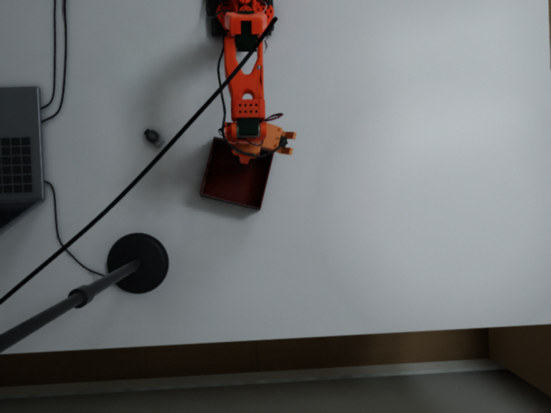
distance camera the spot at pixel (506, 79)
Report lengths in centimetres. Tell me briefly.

Its depth is about 104.4 centimeters.

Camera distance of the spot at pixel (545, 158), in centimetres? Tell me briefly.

105.1 centimeters.

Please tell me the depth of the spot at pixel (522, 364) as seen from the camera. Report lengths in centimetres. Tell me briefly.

Close to 155.0 centimeters.

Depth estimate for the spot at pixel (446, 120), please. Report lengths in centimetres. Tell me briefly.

About 103.8 centimeters.

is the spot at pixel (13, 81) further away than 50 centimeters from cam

yes

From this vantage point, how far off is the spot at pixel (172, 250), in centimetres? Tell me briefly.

Roughly 101.1 centimeters.

